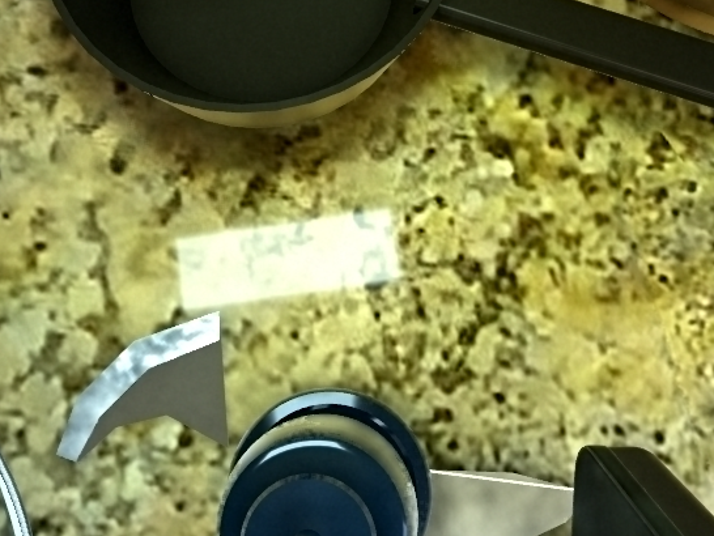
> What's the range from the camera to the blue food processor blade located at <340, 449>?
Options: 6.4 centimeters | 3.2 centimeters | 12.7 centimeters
12.7 centimeters
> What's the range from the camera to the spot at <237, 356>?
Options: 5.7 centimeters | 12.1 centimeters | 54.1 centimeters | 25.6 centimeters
25.6 centimeters
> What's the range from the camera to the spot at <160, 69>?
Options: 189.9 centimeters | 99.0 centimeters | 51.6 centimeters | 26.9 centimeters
26.9 centimeters
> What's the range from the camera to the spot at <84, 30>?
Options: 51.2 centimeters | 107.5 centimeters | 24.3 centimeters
24.3 centimeters
